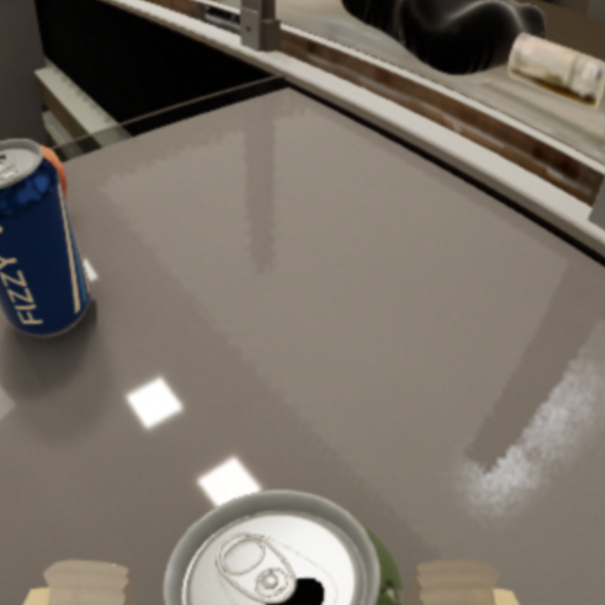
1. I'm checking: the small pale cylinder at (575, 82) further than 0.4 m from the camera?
yep
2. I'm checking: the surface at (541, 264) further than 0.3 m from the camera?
yep
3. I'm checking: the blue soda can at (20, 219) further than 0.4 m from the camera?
nope
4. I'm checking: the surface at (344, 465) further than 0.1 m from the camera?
yep
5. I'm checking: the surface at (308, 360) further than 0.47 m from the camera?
nope
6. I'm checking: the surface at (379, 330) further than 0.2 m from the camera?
yep
